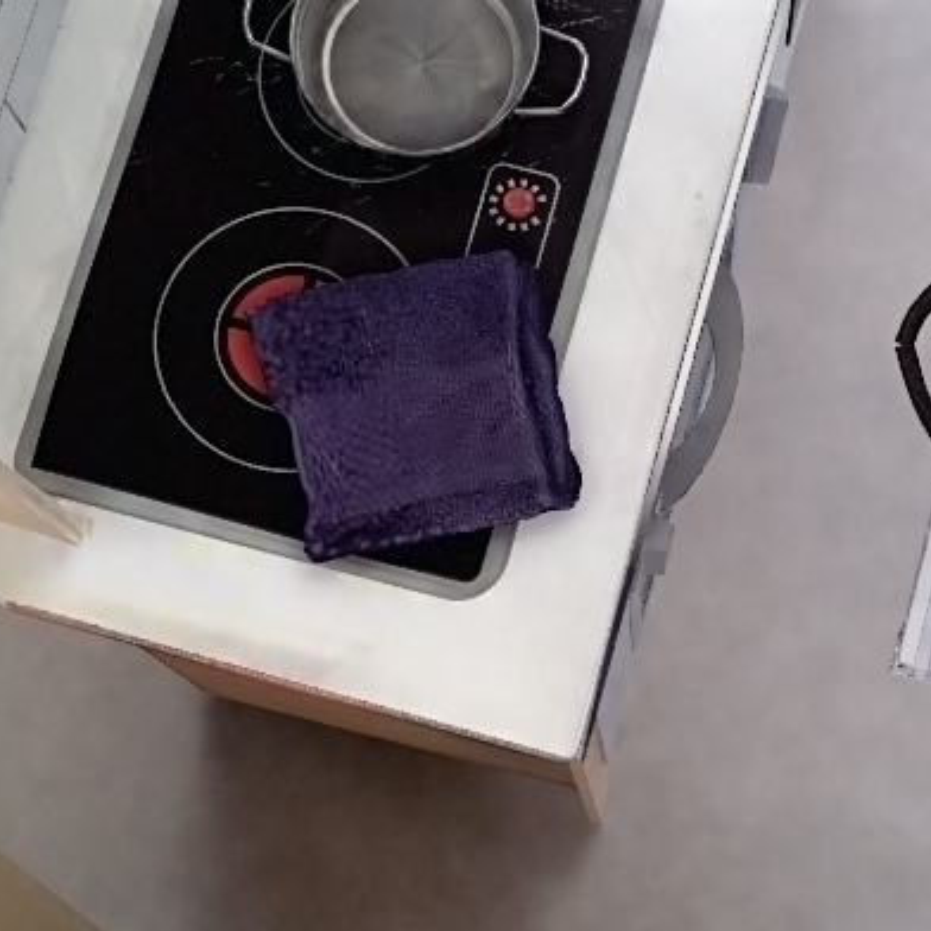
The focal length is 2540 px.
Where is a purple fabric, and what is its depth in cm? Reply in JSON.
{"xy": [364, 393], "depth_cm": 98.9}
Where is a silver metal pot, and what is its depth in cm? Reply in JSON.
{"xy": [426, 108], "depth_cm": 102.3}
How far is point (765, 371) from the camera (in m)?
1.713
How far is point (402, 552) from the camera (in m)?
0.990
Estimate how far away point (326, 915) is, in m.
1.636
